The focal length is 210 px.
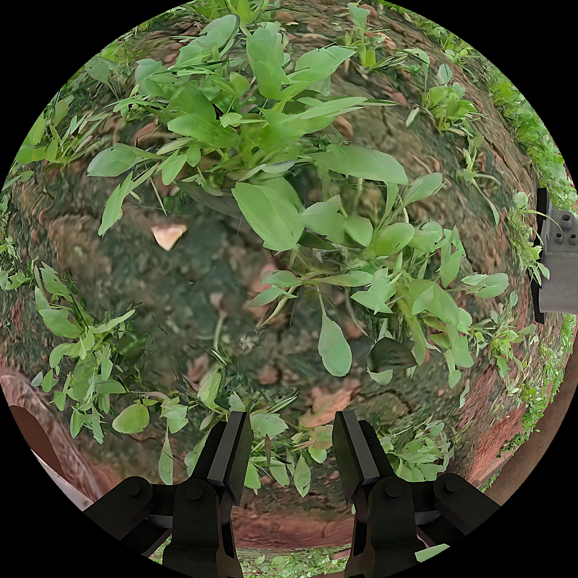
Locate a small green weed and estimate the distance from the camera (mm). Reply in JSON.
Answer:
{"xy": [339, 356], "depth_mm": 94}

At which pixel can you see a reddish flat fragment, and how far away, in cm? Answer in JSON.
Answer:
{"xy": [318, 417], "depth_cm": 12.8}

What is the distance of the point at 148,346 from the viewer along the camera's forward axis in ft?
0.346

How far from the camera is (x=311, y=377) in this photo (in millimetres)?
120

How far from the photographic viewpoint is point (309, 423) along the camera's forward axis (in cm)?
12.9

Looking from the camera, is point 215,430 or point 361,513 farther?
point 215,430

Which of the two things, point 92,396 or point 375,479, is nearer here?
point 375,479

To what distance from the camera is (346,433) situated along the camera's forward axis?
0.062 m

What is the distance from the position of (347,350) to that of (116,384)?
13.4 cm

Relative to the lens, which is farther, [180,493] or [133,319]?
[133,319]

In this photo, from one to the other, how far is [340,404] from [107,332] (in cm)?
17.5

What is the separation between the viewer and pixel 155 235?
0.098m

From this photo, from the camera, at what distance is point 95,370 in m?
0.101

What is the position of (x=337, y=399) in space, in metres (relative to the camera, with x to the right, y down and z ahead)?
(0.034, 0.076, 0.127)

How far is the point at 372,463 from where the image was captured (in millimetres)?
46

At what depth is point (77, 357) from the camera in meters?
0.084

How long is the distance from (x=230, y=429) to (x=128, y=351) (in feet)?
0.303

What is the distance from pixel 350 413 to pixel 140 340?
0.130 meters

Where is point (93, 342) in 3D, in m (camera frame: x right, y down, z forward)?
(-0.108, 0.030, 0.078)

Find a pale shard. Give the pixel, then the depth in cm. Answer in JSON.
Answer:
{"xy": [166, 242], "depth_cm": 10.0}
